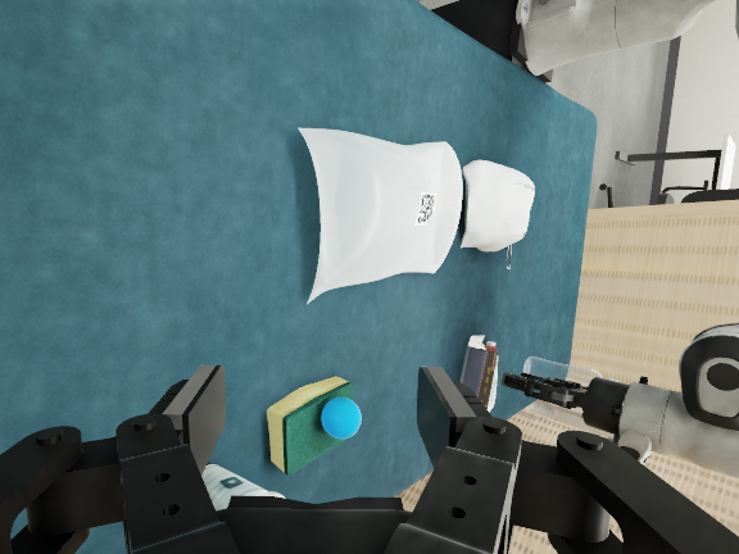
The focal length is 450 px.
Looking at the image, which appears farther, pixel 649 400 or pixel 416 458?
pixel 416 458

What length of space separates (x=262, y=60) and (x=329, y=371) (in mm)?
353

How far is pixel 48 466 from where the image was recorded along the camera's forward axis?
0.270 ft

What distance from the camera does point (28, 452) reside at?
8.6 cm

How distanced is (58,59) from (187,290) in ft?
0.652

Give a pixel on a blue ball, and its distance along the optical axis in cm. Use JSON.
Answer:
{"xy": [335, 413], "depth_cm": 48.7}

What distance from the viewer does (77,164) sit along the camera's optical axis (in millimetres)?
312

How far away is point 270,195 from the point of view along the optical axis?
45.2 cm

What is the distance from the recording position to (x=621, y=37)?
771mm

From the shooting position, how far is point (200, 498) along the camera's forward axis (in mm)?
69

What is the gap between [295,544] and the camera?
6.9 centimetres

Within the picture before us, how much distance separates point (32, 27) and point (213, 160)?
15.6 cm

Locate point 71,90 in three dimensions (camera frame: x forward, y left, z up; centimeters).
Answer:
(30.3, 21.4, 13.4)

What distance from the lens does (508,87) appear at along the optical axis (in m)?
0.832

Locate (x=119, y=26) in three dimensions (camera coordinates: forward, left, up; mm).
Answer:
(323, 189, 190)

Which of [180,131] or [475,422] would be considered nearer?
[475,422]

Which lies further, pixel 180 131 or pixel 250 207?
pixel 250 207

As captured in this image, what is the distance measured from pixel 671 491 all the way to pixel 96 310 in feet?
1.197
